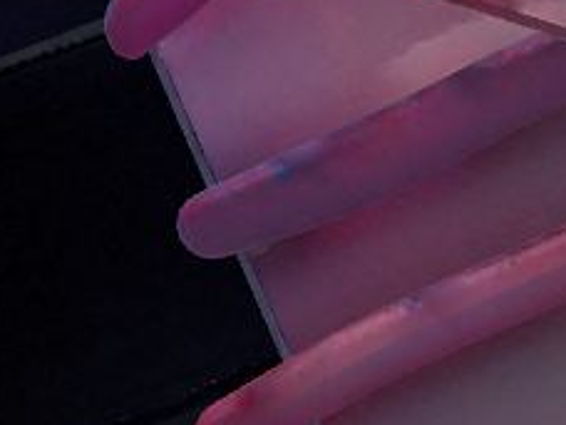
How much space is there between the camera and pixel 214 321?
1.088 ft

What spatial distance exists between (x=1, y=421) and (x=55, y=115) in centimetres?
6.8

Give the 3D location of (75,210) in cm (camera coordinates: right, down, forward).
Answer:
(-4.4, -0.1, 34.6)

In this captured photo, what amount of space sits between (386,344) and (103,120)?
0.20 metres

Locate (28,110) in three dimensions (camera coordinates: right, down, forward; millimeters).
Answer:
(-55, -22, 357)

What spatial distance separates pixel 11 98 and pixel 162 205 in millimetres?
44

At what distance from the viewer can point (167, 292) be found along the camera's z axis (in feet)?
1.10

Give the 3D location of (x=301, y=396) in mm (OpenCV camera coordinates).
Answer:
(2, 19, 166)

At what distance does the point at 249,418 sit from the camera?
165mm

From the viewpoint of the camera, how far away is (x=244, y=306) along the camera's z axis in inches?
13.07

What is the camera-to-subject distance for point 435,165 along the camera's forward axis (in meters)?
0.18

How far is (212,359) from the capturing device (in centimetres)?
32.8

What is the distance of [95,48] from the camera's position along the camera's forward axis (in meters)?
0.36

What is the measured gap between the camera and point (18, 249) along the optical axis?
1.128 feet

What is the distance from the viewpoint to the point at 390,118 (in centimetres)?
17.0
